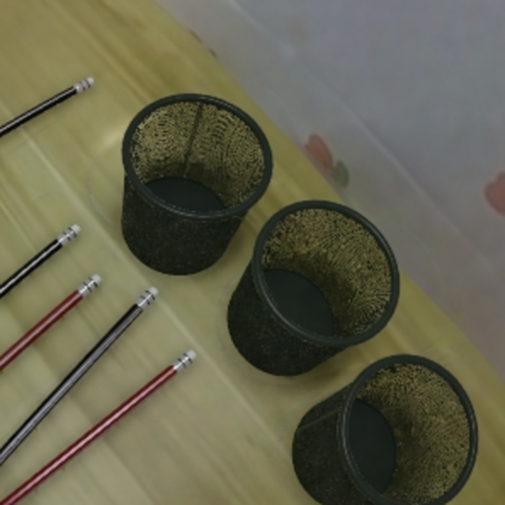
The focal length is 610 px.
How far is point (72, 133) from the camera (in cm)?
43.4
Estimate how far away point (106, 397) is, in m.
0.386
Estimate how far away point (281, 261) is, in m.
0.431
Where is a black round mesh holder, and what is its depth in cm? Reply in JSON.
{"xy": [186, 201], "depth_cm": 43.1}
